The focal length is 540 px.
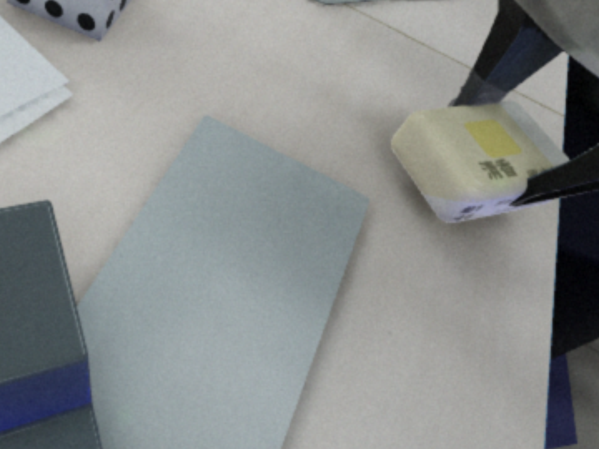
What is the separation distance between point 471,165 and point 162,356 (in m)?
0.156

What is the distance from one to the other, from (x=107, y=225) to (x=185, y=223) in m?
0.032

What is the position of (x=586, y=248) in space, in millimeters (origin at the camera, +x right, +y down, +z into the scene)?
(373, 23, 881)

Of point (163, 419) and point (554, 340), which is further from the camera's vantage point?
point (554, 340)

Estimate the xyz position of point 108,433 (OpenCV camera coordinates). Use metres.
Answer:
(-0.062, 0.065, 0.170)

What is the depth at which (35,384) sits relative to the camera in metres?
0.121

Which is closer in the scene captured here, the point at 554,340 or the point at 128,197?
the point at 128,197

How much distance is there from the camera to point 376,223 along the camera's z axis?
275 millimetres

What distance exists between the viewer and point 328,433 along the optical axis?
0.210 metres

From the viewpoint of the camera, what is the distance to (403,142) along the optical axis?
10.91 inches

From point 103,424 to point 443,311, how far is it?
0.153m

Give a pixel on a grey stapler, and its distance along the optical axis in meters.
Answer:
(29, 341), 0.121 meters

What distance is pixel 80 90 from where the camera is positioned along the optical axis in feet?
0.799

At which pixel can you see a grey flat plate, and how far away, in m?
(190, 376), 0.191 m

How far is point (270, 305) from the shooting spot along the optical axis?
0.220 meters

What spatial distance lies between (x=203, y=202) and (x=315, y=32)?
167mm

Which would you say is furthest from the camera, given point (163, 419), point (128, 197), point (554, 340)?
point (554, 340)

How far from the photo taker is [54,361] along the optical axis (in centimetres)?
12.2

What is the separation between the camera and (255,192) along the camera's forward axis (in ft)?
0.812
